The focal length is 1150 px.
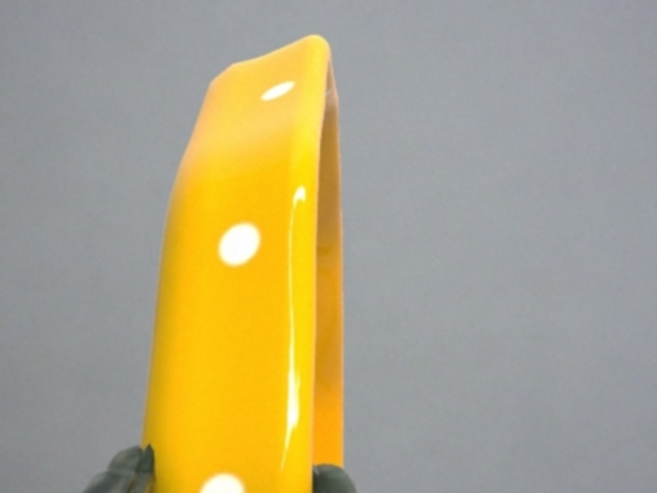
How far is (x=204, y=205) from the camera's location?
14.9 cm

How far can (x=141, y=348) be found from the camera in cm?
68.4

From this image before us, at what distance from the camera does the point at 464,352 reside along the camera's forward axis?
71.2cm

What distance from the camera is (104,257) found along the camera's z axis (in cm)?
64.8

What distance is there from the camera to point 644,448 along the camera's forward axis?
0.77 m

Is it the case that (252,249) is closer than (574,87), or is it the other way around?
(252,249)

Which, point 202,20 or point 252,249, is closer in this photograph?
point 252,249

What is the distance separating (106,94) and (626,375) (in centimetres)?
37.2

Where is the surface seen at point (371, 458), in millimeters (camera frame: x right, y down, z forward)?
(28, 138, 749)

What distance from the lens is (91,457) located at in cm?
72.4

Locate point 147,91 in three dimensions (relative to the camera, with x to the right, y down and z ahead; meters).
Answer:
(-0.094, -0.081, 0.599)

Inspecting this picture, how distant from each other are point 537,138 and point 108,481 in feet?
1.77

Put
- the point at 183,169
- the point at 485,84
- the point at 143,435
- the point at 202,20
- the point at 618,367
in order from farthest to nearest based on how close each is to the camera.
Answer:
the point at 618,367
the point at 485,84
the point at 202,20
the point at 183,169
the point at 143,435

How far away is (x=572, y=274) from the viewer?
691 mm

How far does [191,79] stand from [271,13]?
5.4 centimetres

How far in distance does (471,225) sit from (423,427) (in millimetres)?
150

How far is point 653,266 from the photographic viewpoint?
2.281ft
